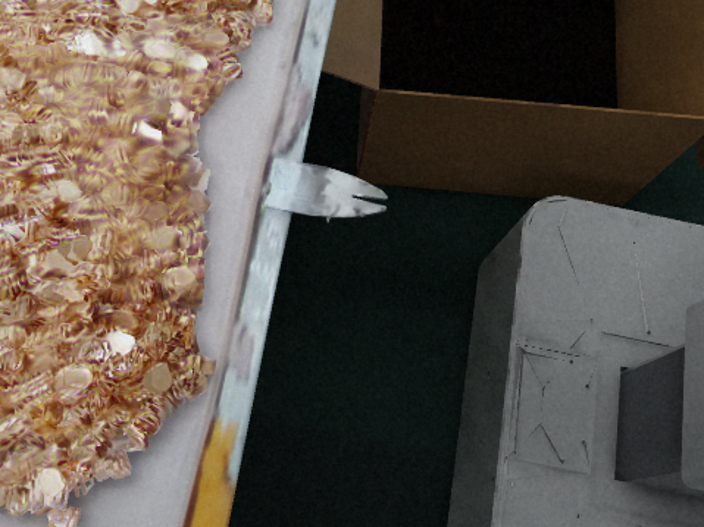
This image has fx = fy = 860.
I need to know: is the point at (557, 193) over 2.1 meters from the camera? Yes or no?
no
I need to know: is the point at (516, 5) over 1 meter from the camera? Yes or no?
yes
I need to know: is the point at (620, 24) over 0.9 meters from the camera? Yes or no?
yes
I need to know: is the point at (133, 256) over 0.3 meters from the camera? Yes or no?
yes
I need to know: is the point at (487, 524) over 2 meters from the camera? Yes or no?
no
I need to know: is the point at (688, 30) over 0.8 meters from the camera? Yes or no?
yes
